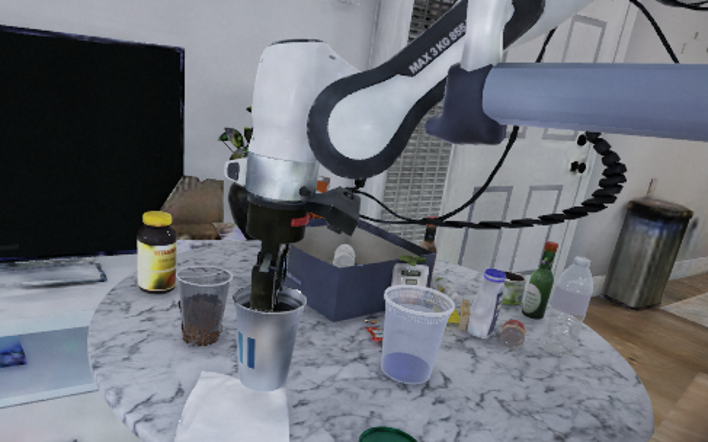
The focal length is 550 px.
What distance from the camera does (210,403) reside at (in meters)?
0.764

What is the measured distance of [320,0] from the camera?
1.976m

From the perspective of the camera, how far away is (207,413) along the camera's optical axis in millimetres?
743

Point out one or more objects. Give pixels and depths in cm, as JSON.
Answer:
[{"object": "cup", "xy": [262, 335], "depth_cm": 68.0}, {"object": "jar", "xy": [159, 263], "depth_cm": 107.4}, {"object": "white bottle", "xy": [484, 329], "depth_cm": 110.5}]

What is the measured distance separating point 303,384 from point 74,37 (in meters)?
1.076

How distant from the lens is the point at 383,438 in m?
0.752

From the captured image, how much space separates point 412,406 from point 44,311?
2.962 feet

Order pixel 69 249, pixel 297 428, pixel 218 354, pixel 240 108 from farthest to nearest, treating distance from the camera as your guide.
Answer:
pixel 240 108
pixel 69 249
pixel 218 354
pixel 297 428

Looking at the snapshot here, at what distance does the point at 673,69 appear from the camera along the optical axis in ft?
0.708

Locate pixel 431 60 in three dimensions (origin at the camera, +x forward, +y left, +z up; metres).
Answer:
(0.530, -0.070, 0.148)

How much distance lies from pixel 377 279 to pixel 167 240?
0.430 meters

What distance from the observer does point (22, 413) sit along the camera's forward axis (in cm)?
124.4

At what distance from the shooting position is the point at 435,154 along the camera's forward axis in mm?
2285

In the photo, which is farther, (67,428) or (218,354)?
(67,428)

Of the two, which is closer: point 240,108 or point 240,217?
point 240,217

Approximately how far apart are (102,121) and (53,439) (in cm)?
83.2

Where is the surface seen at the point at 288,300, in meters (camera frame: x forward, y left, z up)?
(0.755, 0.092, -0.111)

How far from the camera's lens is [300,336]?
101.4 centimetres
